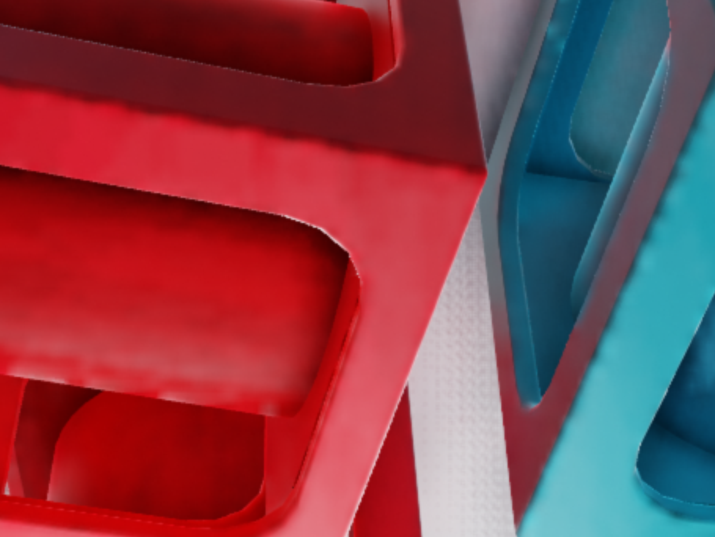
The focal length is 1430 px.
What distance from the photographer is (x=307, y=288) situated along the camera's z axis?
0.332 feet

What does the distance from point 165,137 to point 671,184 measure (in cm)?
3.1

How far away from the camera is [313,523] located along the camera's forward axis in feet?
0.353

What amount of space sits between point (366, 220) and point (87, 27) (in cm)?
2.6

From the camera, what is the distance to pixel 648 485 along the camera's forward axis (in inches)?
4.26

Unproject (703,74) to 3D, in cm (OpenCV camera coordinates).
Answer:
(2.0, -1.1, 8.6)

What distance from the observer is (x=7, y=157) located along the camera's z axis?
0.279ft

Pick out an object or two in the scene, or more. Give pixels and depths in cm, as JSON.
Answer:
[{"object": "red cube", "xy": [181, 165], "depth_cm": 8.6}]

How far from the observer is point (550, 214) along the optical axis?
0.445 feet

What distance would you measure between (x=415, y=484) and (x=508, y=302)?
2.0 cm

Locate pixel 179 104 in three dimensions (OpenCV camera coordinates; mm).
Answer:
(-10, -10, 84)

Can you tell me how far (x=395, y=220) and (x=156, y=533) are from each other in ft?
0.115

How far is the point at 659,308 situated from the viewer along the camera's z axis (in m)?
0.095

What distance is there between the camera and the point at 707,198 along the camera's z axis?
3.51 inches

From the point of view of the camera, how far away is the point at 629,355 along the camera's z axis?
0.097 m
